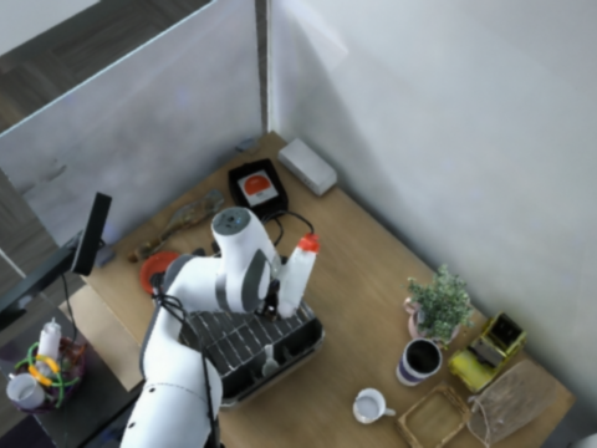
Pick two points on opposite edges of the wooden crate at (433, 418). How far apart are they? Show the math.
Actual size ≈ 16.7 cm
Opposite edges: (409, 442), (459, 398)
Size in the image = √((459 − 409)² + (442 − 398)²) = 67 px
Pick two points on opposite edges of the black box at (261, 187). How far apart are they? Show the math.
Actual size ≈ 15.0 cm
Opposite edges: (232, 199), (280, 181)
Size in the image = √((280 − 232)² + (199 − 181)²) = 51 px
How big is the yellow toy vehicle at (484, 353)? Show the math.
Actual size ≈ 20.1 cm
Opposite edges: (460, 380), (514, 322)
Size in the image = √((514 − 460)² + (380 − 322)²) = 79 px
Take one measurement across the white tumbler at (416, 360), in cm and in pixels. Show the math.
Actual size ≈ 8.3 cm
Opposite edges: (405, 349), (430, 375)
Size in the image = √((430 − 405)² + (375 − 349)²) = 36 px
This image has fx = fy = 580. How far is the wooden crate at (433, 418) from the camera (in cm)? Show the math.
Depth = focal length × actual size ÷ size in the image = 580 × 16.7 ÷ 67 = 144.6 cm
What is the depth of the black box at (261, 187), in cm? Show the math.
Depth = focal length × actual size ÷ size in the image = 580 × 15.0 ÷ 51 = 170.6 cm
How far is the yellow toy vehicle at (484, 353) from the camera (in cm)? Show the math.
Depth = focal length × actual size ÷ size in the image = 580 × 20.1 ÷ 79 = 147.6 cm
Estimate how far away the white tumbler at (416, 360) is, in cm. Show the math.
Depth = focal length × actual size ÷ size in the image = 580 × 8.3 ÷ 36 = 133.7 cm
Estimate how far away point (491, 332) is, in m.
1.464
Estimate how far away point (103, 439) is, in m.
1.702
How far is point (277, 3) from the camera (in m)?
1.453
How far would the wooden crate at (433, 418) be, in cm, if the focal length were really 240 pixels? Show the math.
Depth = focal length × actual size ÷ size in the image = 240 × 16.7 ÷ 67 = 59.8 cm
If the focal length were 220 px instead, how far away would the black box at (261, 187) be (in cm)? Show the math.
Depth = focal length × actual size ÷ size in the image = 220 × 15.0 ÷ 51 = 64.7 cm
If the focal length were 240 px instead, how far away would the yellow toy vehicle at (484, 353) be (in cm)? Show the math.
Depth = focal length × actual size ÷ size in the image = 240 × 20.1 ÷ 79 = 61.1 cm
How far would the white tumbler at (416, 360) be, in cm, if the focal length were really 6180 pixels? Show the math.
Depth = focal length × actual size ÷ size in the image = 6180 × 8.3 ÷ 36 = 1424.8 cm
